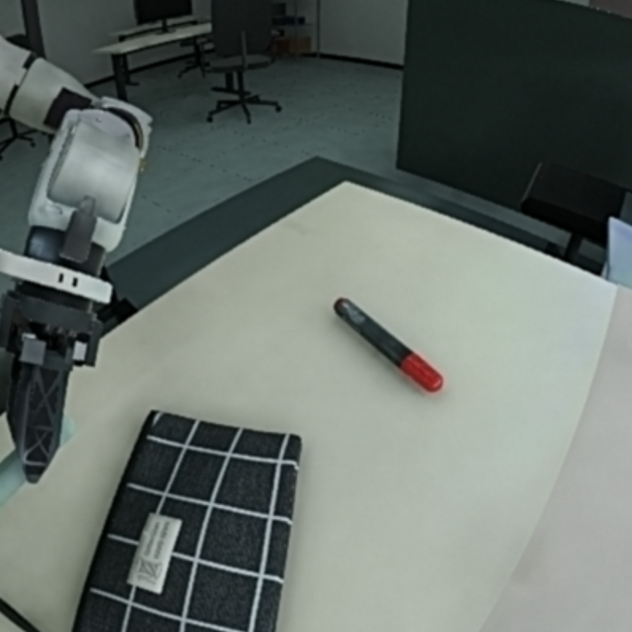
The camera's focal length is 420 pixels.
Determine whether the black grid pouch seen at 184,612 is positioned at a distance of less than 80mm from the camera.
No
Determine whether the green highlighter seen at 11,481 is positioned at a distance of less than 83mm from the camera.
No
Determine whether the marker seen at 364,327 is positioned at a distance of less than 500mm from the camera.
Yes
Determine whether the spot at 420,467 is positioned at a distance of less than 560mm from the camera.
Yes
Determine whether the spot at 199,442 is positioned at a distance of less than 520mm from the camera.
Yes
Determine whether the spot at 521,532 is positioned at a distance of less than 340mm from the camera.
Yes
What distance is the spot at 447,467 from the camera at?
282mm
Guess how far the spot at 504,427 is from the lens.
300mm
